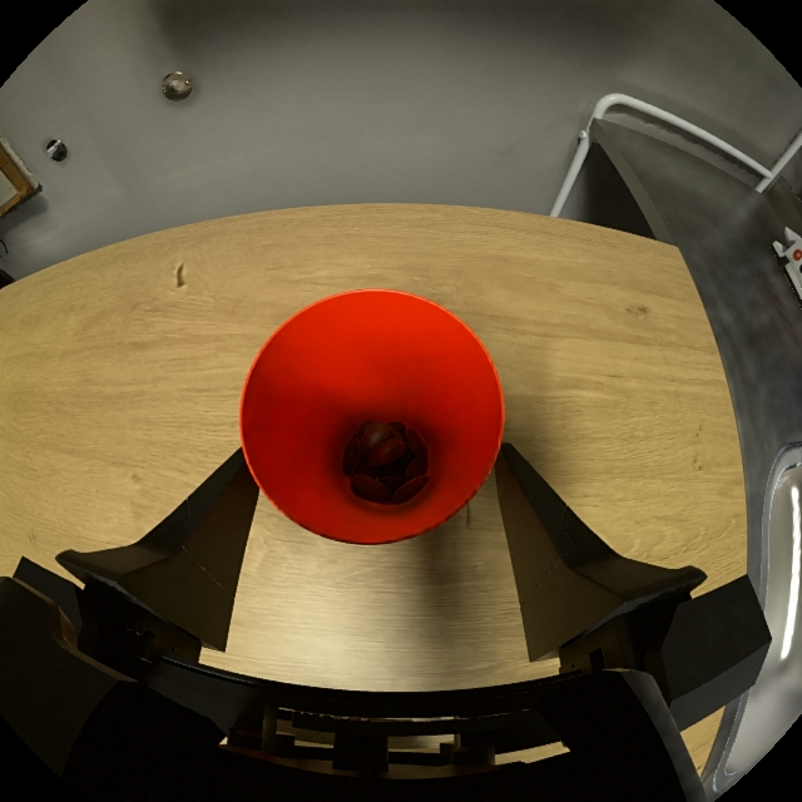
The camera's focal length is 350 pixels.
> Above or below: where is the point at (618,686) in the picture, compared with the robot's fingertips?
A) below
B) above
A)
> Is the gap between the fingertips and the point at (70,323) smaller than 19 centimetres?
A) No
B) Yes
A)
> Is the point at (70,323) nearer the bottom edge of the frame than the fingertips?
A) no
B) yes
A)
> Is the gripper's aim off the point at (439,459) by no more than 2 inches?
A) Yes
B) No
B)
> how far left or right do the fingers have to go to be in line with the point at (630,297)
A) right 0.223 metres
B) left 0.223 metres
A)
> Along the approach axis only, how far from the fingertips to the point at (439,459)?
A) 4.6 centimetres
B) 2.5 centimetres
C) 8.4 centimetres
A)
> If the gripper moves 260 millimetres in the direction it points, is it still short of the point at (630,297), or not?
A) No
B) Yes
A)
